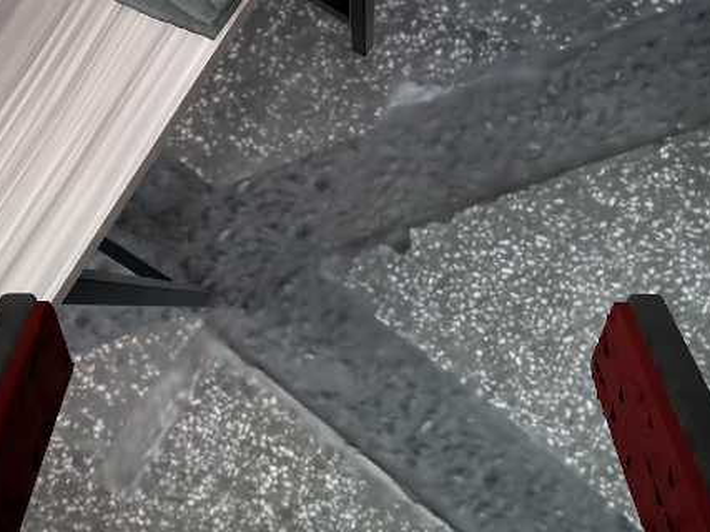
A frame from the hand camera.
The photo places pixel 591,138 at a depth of 32.8 inches.
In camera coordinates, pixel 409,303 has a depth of 32.2 inches.
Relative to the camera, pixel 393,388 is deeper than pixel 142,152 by 16.8 inches.
